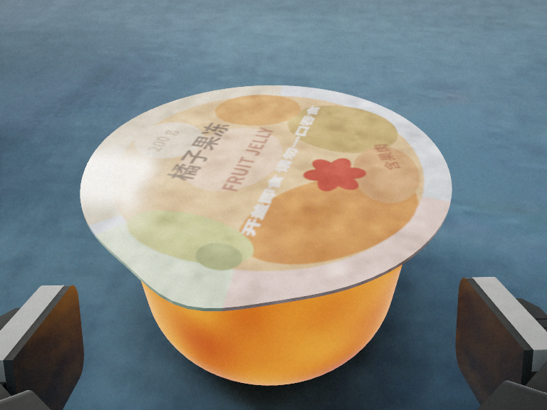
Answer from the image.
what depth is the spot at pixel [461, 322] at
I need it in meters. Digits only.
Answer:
0.144
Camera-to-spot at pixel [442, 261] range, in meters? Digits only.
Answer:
0.214
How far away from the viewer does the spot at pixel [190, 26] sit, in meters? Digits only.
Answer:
0.381
